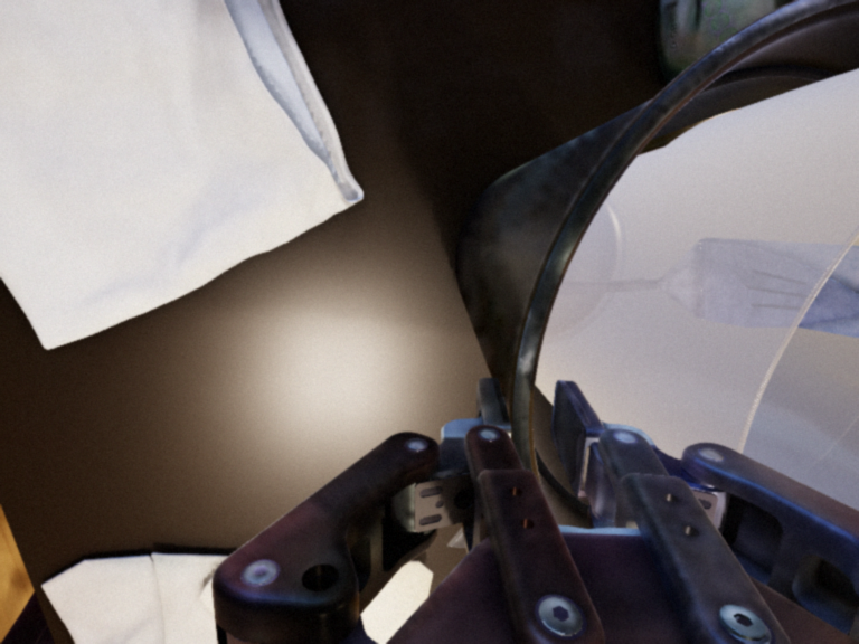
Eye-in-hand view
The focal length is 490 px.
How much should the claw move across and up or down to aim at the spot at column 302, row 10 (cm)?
left by 13 centimeters and up by 19 centimeters
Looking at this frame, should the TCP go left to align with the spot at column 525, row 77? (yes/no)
no
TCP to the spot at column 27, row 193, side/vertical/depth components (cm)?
left by 31 centimeters, up by 6 centimeters and forward by 18 centimeters
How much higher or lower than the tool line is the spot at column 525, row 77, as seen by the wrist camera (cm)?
up by 15 centimeters
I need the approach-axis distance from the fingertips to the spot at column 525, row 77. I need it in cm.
30 centimeters
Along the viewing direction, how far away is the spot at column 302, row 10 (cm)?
36 centimeters
